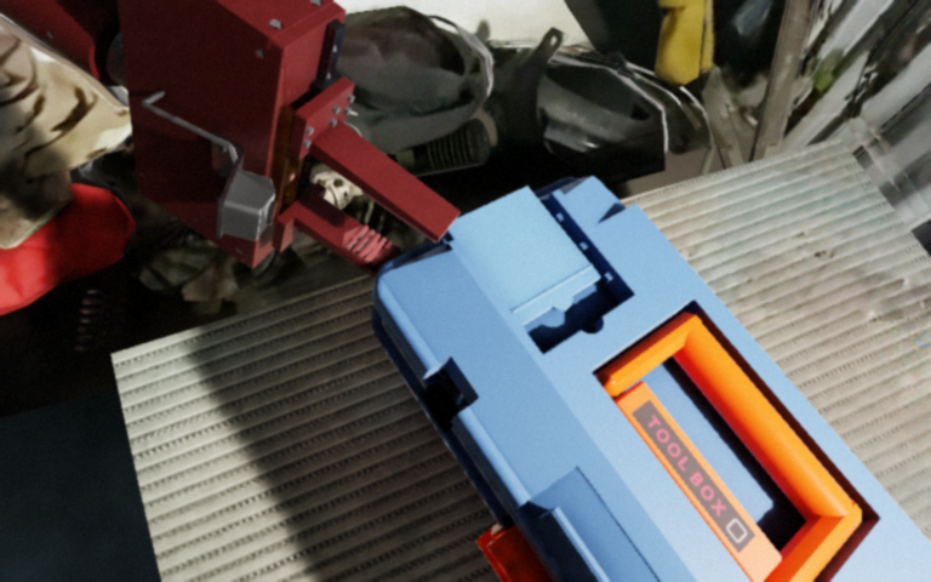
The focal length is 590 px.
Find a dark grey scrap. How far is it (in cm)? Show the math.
Pixel: (613, 141)
Endpoints: (520, 61), (657, 171)
Span in the image = sqrt((657 - 520)^2 + (171 - 61)^2) = 176 px
Real span: about 23.1 cm
Depth = focal length * real span / span in the image = 590 * 23.1 / 176 = 77.4 cm
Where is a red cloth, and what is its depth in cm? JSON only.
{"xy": [43, 263], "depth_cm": 59.8}
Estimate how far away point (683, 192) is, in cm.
53.4
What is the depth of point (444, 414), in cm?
31.6
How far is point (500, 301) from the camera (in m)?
0.296
